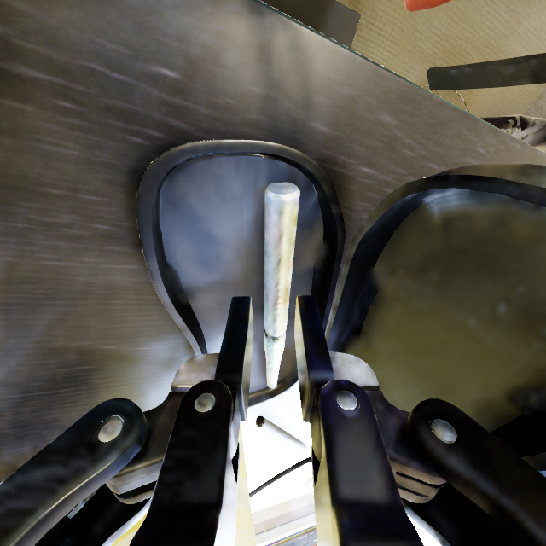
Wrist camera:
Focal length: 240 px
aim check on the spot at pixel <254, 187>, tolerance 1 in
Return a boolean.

False

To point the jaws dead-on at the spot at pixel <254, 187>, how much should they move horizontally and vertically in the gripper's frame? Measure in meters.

Move 0.007 m left and 0.049 m up.

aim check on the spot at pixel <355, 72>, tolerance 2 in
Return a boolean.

False

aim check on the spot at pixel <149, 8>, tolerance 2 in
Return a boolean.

False

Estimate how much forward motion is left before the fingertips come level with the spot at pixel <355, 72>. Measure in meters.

0.023 m more.

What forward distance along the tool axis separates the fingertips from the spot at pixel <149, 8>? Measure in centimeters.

Close to 0.5 cm.

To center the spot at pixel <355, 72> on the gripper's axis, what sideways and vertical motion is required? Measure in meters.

The gripper should go 0.025 m right and 0.080 m up.

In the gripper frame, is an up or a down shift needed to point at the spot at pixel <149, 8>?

It's up in the gripper's frame.

